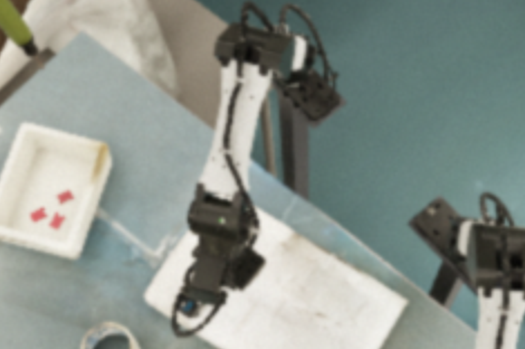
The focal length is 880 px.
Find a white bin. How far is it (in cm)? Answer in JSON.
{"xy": [32, 153], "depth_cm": 154.7}
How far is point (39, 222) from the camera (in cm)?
152.0
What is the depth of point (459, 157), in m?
2.465
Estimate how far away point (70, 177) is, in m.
1.549
